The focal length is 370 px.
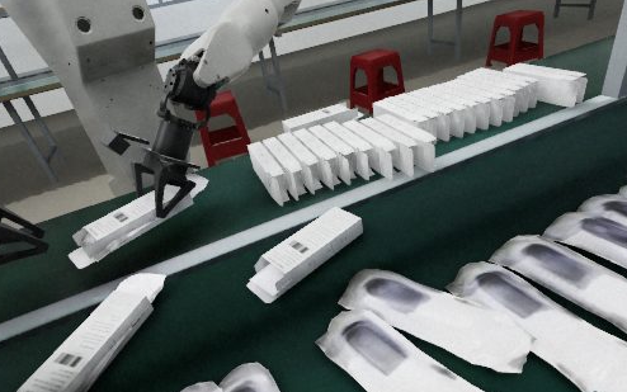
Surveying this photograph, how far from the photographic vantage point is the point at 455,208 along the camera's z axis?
62.6 cm

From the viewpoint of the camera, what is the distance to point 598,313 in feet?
1.339

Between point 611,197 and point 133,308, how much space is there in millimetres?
717

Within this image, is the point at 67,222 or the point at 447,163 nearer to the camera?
the point at 447,163

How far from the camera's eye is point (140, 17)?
2.814ft

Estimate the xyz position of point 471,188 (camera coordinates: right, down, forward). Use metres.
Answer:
(0.284, -0.014, 0.668)

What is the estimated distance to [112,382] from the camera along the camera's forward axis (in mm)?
448

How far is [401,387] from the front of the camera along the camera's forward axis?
1.196 ft

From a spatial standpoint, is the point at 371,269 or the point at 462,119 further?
the point at 462,119

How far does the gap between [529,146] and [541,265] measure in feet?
1.251

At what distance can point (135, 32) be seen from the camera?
2.688ft

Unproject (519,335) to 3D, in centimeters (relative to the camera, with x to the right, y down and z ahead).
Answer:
(21.9, 14.8, 39.3)

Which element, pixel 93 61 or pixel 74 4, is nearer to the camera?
pixel 74 4

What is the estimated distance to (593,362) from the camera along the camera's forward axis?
0.355 metres

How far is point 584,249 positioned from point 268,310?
0.427 m

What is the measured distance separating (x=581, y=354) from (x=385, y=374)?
0.629 feet

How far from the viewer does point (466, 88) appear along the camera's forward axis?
898 millimetres
